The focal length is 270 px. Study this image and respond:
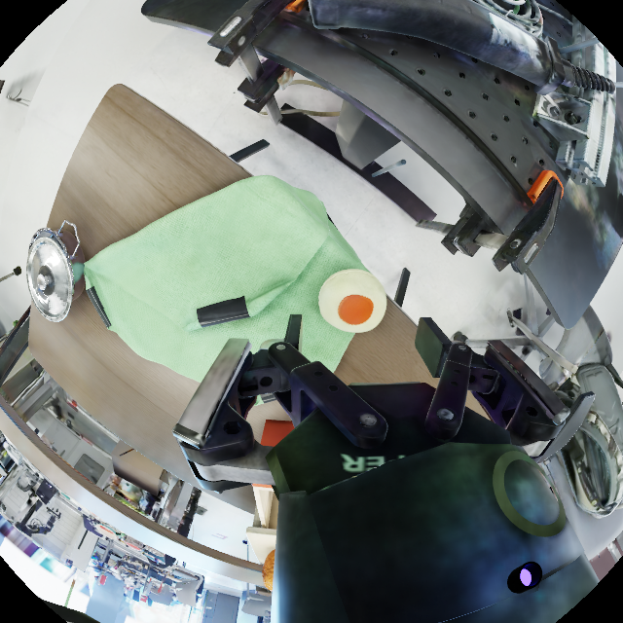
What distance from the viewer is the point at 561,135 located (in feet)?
0.423

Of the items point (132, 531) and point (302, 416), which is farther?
point (132, 531)

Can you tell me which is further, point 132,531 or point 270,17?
point 132,531

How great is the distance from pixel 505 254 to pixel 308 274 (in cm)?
16.4

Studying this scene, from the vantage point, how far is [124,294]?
0.792ft

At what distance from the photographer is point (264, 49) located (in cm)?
14.0

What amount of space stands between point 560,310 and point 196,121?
1.089 m

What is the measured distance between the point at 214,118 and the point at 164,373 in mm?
884

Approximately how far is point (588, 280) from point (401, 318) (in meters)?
0.250

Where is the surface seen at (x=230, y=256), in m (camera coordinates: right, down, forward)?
(-0.068, -0.046, 0.219)

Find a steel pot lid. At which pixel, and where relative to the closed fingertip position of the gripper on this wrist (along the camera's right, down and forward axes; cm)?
(55, 278), offset (-30.8, -4.3, 2.7)

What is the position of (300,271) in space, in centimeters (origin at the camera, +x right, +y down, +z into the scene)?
(-0.9, -3.4, 22.6)

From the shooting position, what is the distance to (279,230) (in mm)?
211

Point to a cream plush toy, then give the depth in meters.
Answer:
(347, 289), 0.199 meters

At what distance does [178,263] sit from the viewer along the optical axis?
225 millimetres

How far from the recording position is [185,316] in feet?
0.792

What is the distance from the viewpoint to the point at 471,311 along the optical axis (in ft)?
3.292

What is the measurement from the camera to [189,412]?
0.075 metres

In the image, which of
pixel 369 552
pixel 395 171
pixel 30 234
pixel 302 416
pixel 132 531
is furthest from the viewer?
pixel 30 234
